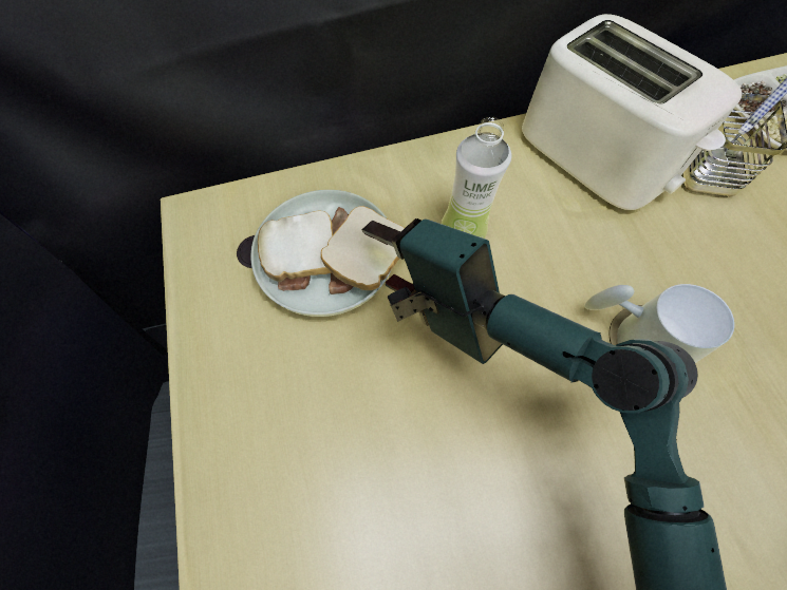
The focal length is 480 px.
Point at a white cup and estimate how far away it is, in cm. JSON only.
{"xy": [697, 322], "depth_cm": 58.4}
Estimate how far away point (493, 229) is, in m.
0.71
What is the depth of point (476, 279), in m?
0.45
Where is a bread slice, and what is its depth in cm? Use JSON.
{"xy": [285, 255], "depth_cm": 68.2}
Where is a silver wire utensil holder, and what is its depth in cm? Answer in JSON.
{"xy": [737, 182], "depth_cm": 70.2}
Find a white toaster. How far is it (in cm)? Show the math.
Position in the image: (614, 135)
Endpoints: (543, 68), (698, 154)
Size in the image = sqrt((698 - 543)^2 + (154 - 68)^2) = 177 px
Actual size: about 22.8 cm
Depth = focal length * actual size / size in the image = 480 * 22.8 / 177 = 61.8 cm
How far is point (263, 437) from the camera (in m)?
0.61
